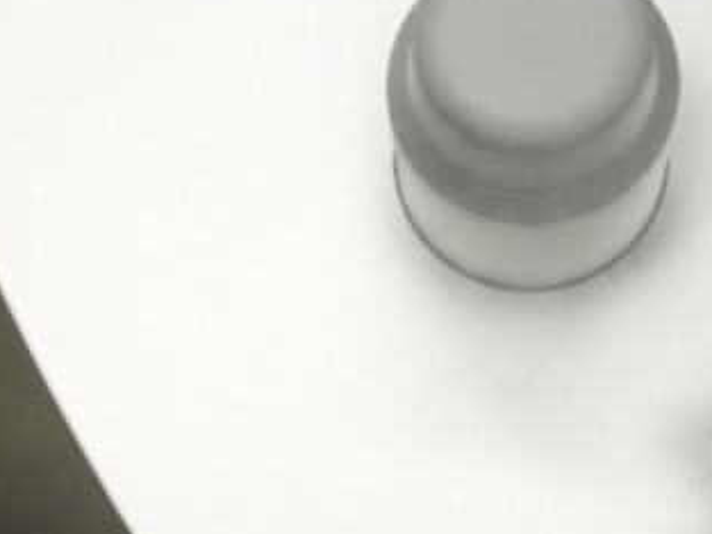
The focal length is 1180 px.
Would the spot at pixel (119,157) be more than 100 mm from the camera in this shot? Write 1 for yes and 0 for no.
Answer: 1
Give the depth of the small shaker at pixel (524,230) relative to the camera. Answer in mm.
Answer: 159
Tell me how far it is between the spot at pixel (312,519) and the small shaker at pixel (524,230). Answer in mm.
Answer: 73
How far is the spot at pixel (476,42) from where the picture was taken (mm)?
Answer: 137
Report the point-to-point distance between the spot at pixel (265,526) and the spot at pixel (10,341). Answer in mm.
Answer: 810
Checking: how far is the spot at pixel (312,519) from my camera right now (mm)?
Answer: 204
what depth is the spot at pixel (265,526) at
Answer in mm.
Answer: 205
